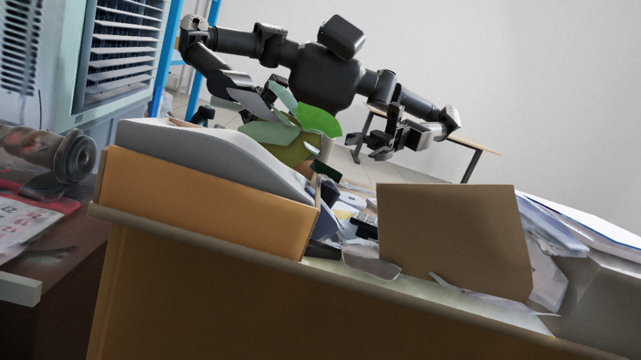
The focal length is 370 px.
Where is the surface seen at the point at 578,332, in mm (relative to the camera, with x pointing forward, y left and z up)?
(692, -480, -285)

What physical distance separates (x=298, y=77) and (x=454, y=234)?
92.7cm

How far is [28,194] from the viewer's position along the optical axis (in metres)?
0.952

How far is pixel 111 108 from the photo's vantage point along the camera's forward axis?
6.101 feet

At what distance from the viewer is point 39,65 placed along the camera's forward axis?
1.291 m

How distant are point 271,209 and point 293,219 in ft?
0.130

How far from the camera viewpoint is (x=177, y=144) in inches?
22.81

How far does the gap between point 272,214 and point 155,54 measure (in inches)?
81.64

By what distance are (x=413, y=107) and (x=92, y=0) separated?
126.0 cm

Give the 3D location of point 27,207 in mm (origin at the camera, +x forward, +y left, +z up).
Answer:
(917, 723, -67)

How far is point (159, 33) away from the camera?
2.241m

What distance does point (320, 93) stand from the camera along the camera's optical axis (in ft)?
4.556

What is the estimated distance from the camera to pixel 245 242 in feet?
2.046

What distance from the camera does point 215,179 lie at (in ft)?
1.928

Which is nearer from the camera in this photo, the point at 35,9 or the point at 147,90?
the point at 35,9

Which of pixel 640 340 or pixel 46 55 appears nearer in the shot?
pixel 640 340

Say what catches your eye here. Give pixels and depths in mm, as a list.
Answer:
- large grey bag (189, 142): 579 mm
- grey-brown cylinder (54, 154): 987 mm
- cardboard sheet (417, 228): 623 mm
- green packaging (313, 114): 760 mm
- folder (564, 235): 709 mm
- orange-brown open container (289, 229): 617 mm

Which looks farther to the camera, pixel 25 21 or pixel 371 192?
pixel 25 21
